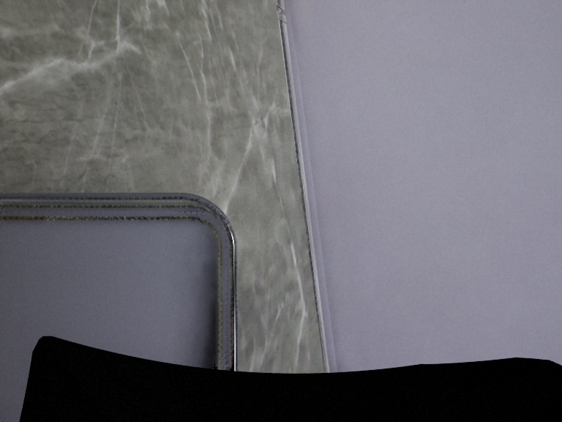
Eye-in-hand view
[request] Of the two, the point at (35, 22) and the point at (186, 271), which is closest to the camera?
[reply] The point at (186, 271)
[request] The point at (256, 207) and the point at (91, 268): which is further from the camera?
[reply] The point at (256, 207)
[request] Compare the depth of the point at (180, 234) and the point at (5, 177). Which is farther?
[reply] The point at (5, 177)
[request] what is distance of the point at (379, 216) to the camera
Report lengths in mm. Write numbers in words.
[reply] Five hundred sixty-five millimetres
